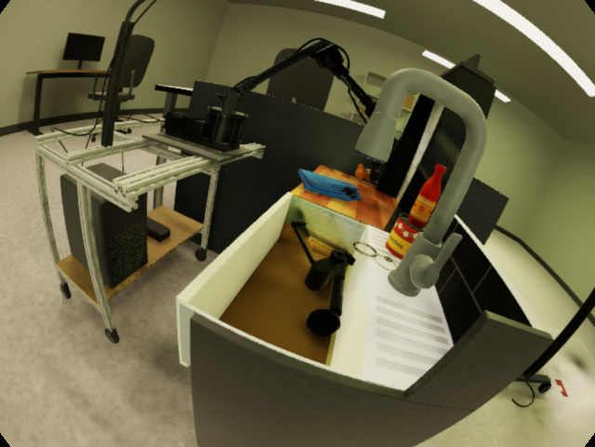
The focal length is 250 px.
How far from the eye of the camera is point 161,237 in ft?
2.46

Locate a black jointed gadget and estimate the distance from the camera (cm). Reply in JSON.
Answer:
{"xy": [324, 275], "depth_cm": 38.2}

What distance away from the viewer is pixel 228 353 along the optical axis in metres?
0.18

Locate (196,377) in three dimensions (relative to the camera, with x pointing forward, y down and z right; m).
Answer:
(0.213, 0.160, -0.105)

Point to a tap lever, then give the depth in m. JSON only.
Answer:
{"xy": [422, 266], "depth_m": 0.249}

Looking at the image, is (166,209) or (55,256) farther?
(166,209)

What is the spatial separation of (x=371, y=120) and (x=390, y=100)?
0.091 ft

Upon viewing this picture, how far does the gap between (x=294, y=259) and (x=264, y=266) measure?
0.07m

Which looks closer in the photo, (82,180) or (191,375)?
(191,375)

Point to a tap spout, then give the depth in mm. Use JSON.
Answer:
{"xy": [377, 140], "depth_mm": 218}

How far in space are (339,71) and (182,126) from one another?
1.319ft

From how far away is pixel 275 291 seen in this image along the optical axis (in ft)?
1.21

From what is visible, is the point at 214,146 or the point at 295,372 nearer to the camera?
the point at 295,372

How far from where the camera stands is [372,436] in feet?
0.62

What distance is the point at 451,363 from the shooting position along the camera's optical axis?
129mm

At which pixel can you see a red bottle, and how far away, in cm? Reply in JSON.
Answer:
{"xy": [420, 210], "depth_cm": 35.1}

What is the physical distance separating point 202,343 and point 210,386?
81mm

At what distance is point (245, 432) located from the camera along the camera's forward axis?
0.832ft

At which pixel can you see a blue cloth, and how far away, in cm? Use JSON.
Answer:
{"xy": [332, 186], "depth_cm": 58.0}

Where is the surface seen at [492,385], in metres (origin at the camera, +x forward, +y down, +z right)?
(0.129, 0.131, 0.158)

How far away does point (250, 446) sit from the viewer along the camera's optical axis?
284 millimetres

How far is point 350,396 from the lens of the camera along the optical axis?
16.3 cm
